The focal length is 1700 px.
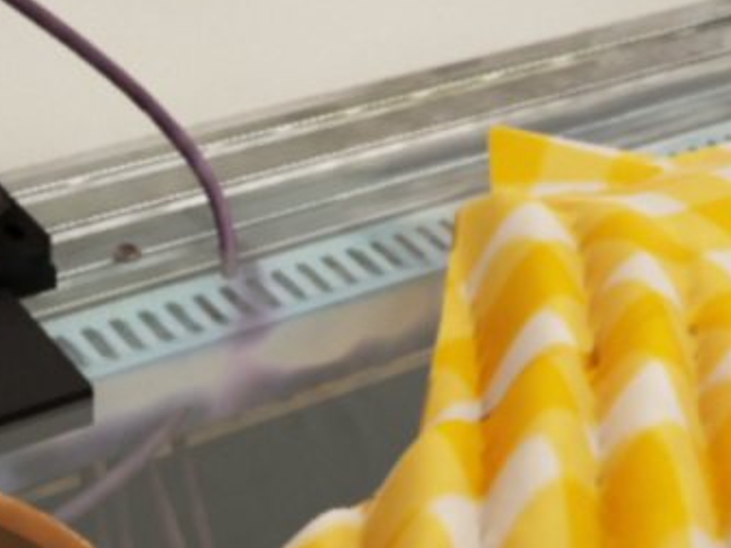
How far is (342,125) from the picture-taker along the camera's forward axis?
0.73 m

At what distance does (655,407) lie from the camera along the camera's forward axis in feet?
1.57

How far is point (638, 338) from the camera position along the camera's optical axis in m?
0.51

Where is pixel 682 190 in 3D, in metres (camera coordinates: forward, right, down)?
(0.602, 0.111, -0.030)

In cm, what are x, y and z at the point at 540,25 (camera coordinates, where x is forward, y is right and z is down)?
(81.9, 8.4, -12.0)

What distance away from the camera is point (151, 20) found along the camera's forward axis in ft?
2.60

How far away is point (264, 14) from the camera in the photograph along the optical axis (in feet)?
2.65

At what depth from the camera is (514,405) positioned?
487 mm

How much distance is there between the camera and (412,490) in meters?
0.47

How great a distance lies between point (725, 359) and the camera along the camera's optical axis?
1.670ft

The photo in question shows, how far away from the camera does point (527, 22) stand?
82.0 centimetres
